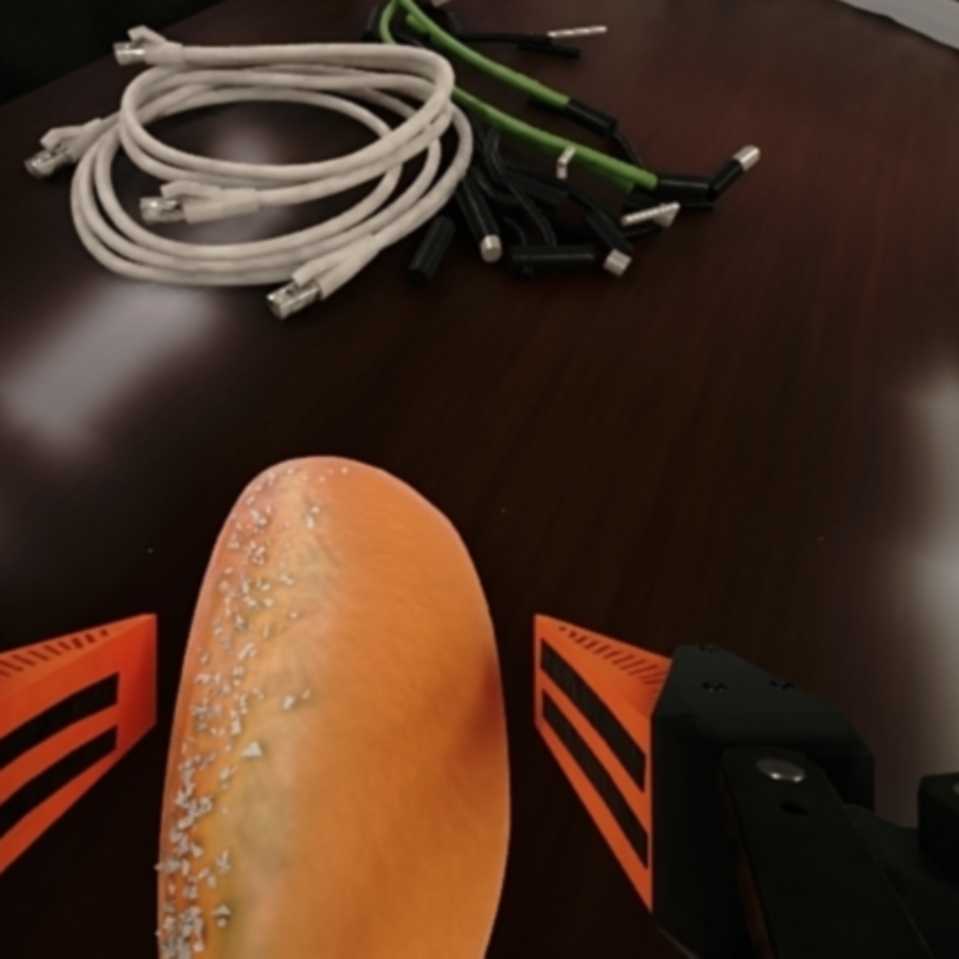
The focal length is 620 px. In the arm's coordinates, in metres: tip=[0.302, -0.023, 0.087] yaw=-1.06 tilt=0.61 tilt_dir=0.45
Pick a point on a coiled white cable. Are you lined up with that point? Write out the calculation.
Coiled white cable: pixel (213, 197)
Going straight down, the gripper lands at: (346, 699)
Error right in the image ~ -0.063 m
Error up in the image ~ 0.195 m
Image right, in the arm's axes = (cos(yaw), sin(yaw)) = (cos(-1.06), sin(-1.06)) = (0.489, -0.872)
Image up, in the arm's axes = (-sin(yaw), cos(yaw)) = (0.872, 0.489)
Move = error right * image right + error up * image up = -0.063 * (0.489, -0.872) + 0.195 * (0.872, 0.489) = (0.139, 0.150) m
New position = tip + move = (0.302, -0.023) + (0.139, 0.150) = (0.441, 0.127) m
Length of the move = sqrt(0.139**2 + 0.150**2) = 0.205 m
Lined up (within 0.02 m)? 0.205 >= 0.02, so no
